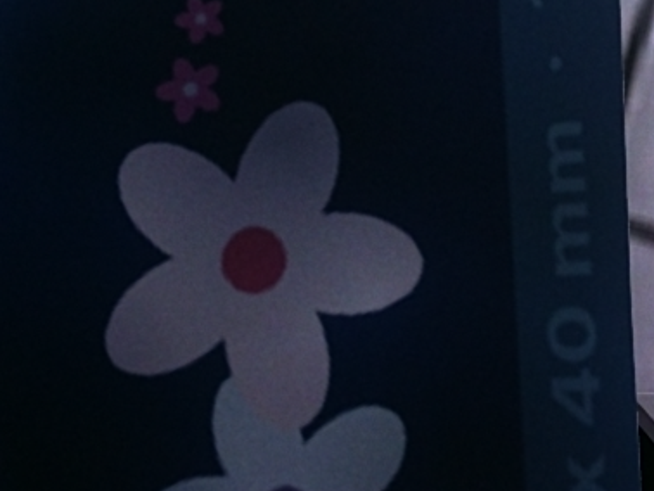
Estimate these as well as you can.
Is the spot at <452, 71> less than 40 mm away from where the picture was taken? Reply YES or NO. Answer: NO
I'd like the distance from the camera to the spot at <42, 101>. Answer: 66 mm
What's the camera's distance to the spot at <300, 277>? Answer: 67 mm
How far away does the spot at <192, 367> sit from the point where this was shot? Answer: 66 mm
